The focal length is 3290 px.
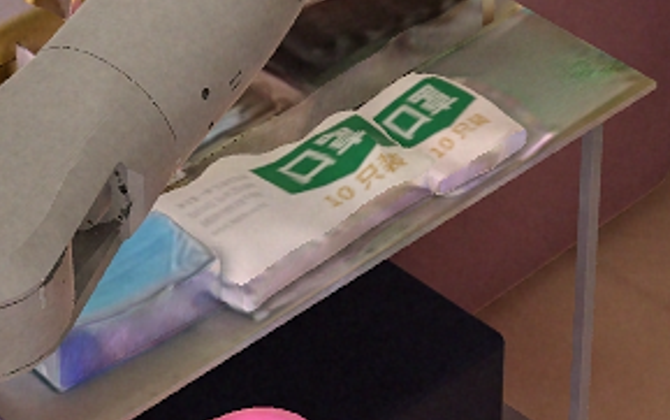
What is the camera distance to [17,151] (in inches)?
77.66

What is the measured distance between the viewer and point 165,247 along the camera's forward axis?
3.043 meters

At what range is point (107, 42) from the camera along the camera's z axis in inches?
79.78

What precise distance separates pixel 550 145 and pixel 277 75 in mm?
278

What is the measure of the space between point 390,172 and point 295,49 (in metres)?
0.191

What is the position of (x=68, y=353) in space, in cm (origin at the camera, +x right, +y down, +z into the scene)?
(-23.9, 12.9, 295.5)

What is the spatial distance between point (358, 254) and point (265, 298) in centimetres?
11.9

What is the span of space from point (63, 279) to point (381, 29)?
4.494ft

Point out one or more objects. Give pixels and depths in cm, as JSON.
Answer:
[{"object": "mask bag", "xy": [337, 163], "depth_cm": 314.9}]

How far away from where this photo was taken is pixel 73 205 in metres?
1.959

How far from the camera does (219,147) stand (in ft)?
10.459

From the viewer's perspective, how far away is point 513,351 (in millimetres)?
4144

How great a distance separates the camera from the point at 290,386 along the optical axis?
3.484 meters

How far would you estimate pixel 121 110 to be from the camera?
2.003 meters

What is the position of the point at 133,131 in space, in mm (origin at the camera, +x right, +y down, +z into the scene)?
(-123, -48, 2003)
